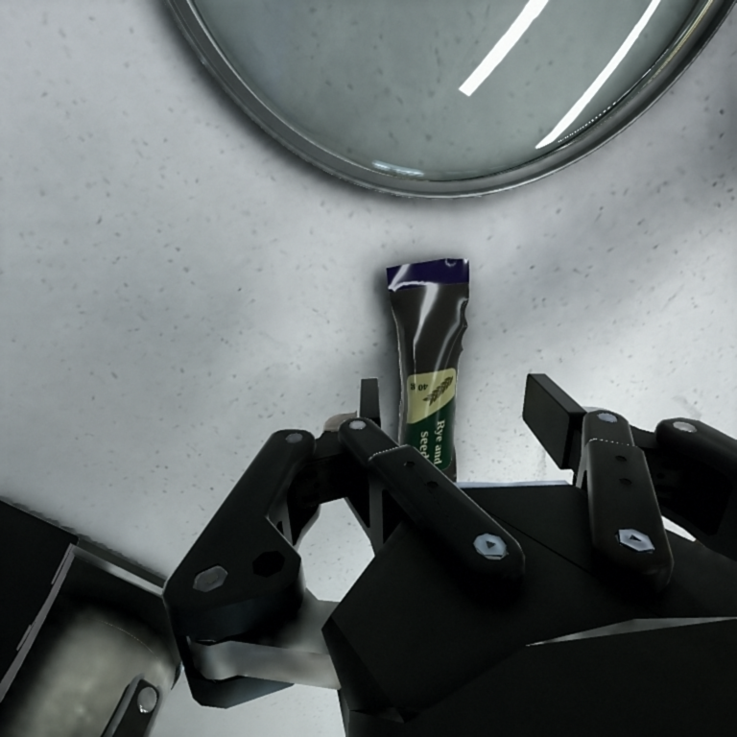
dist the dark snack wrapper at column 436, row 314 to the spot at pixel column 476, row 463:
0.116 m
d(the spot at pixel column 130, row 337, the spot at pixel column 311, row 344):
0.109 m
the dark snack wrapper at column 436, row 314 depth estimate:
0.224 m
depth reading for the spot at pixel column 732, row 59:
0.195 m
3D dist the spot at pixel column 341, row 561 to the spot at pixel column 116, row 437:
0.184 m
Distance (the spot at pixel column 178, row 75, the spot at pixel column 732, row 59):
0.271 m
